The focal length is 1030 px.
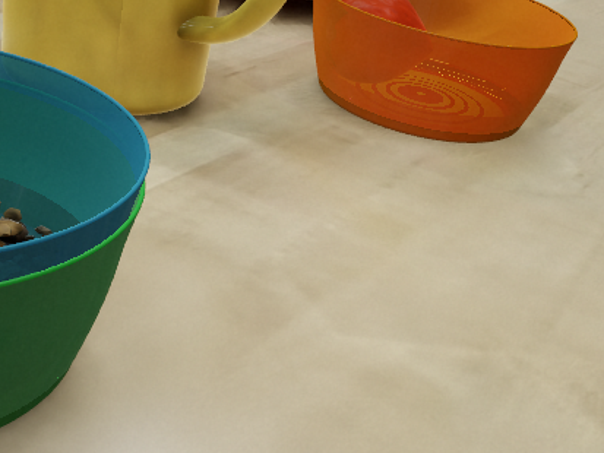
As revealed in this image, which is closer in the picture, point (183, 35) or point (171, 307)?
point (171, 307)

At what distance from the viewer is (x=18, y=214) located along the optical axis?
272mm

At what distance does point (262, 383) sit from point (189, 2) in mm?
178

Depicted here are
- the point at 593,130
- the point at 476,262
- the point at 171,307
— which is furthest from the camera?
the point at 593,130

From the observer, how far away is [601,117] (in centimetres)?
51.1

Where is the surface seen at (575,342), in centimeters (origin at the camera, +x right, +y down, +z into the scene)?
(8.2, 3.5, 31.0)

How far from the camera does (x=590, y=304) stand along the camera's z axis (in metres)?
0.333

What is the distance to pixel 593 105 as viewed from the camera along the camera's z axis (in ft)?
1.724

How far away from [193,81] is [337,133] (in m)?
0.062

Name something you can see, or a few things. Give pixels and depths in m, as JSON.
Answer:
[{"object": "orange bowl", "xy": [496, 82], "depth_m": 0.419}]

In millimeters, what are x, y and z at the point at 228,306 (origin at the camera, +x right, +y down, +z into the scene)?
(-21, 22, 291)

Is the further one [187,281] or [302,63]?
[302,63]

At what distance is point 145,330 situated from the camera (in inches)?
10.73

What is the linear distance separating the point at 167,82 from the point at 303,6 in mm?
212

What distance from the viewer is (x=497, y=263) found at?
0.347 meters

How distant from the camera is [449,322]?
307mm

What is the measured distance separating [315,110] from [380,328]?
0.169 m

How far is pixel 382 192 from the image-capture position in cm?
38.1
